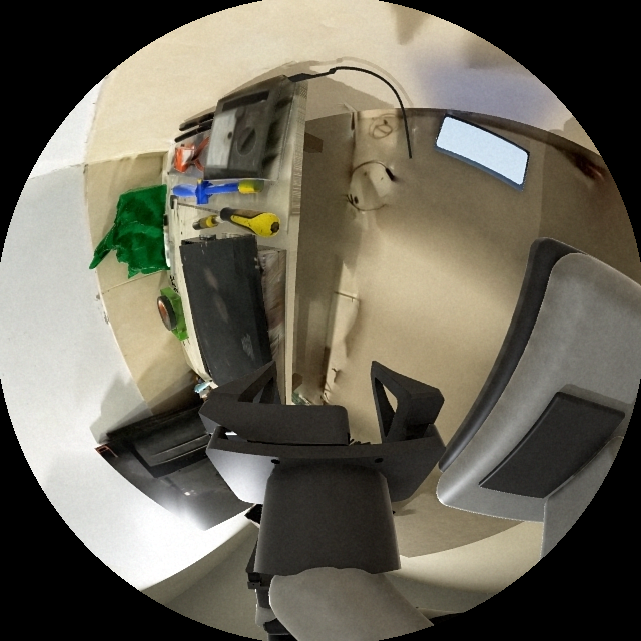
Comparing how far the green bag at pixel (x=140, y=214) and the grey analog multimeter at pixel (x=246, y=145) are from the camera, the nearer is the grey analog multimeter.
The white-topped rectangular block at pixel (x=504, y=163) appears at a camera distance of 7.9 inches.
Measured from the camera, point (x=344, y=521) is 2.1 inches away.
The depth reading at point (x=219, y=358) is 16.6 inches.
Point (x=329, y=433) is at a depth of 3.2 inches.
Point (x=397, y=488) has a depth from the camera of 3.5 inches.
